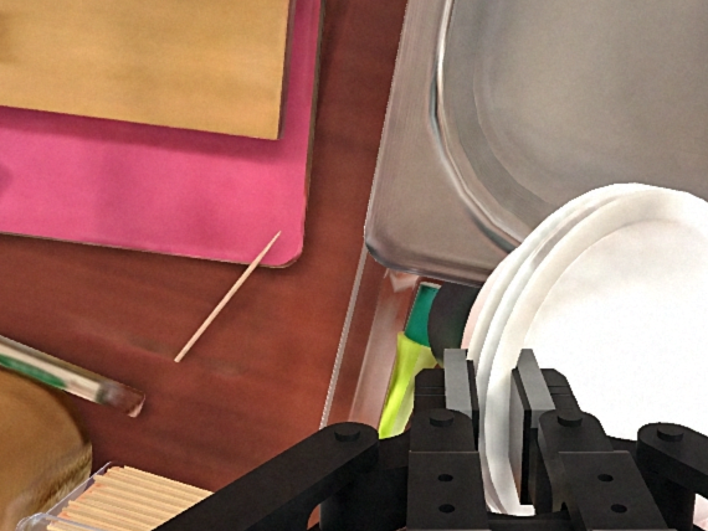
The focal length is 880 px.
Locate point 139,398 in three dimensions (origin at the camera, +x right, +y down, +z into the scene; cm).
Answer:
(-10.6, 6.7, 44.4)

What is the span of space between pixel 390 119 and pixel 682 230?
91mm

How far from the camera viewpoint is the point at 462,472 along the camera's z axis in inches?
5.57

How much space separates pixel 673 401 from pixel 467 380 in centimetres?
8.9

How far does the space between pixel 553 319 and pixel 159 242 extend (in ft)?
0.782

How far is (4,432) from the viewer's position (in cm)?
39.9

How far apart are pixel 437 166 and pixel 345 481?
12.8cm

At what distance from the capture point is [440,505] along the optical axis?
0.132 meters

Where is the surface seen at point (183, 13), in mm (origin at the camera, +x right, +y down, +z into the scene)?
(-74, -110, 388)

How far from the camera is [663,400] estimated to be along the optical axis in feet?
0.816

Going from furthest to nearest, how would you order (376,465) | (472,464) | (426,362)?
(426,362) > (376,465) > (472,464)

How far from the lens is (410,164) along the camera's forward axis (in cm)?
26.3

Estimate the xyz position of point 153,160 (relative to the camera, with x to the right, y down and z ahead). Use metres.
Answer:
(-0.094, -0.049, 0.418)

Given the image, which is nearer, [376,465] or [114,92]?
[376,465]

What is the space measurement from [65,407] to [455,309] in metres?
0.208

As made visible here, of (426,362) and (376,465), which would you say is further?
(426,362)

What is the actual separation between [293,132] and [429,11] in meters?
0.162

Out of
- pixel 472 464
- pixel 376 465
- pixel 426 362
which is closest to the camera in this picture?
pixel 472 464

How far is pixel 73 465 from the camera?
43.9cm

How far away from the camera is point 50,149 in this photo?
0.424 m

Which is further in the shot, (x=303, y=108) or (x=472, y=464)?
(x=303, y=108)

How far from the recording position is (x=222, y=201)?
41.8 cm

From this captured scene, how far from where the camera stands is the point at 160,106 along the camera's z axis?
397 mm
